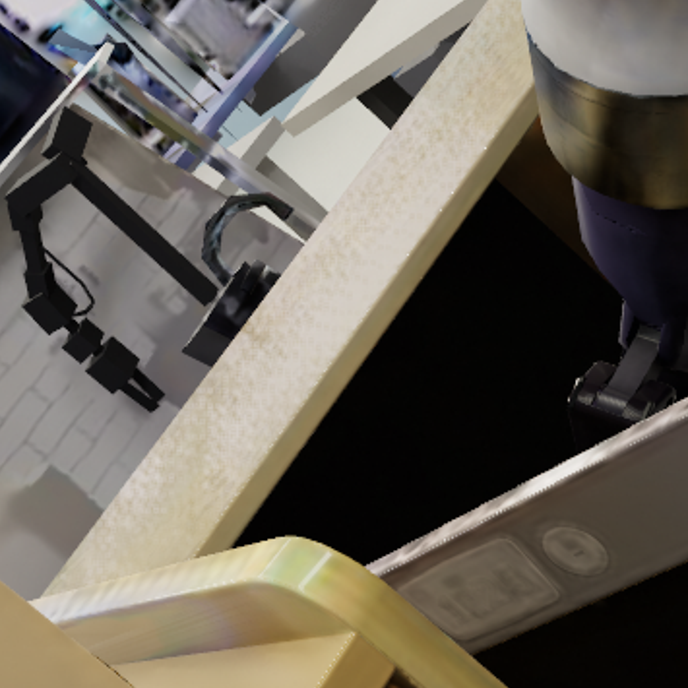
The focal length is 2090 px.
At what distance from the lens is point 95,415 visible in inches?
103.86

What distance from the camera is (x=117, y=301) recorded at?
2596 mm

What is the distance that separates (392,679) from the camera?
42.3 centimetres

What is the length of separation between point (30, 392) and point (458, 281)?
182.5cm

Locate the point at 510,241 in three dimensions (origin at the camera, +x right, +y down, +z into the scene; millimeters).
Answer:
(69, -43, 873)

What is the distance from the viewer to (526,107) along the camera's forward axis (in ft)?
2.392

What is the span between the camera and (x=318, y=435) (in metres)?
0.818

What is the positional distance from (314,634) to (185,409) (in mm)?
388

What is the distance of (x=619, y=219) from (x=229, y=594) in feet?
0.759

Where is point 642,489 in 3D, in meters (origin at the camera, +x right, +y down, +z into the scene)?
(0.067, 0.033, 0.474)

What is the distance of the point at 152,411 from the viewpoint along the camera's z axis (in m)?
2.516

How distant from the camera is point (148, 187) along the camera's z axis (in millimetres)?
2556

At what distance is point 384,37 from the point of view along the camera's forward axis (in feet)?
8.507

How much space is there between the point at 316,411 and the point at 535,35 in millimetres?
154

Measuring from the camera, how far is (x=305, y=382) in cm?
68.7

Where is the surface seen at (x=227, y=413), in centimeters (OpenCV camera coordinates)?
(-4.2, 2.5, 74.7)

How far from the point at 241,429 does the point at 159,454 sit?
8.5 centimetres

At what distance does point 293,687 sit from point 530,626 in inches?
4.81
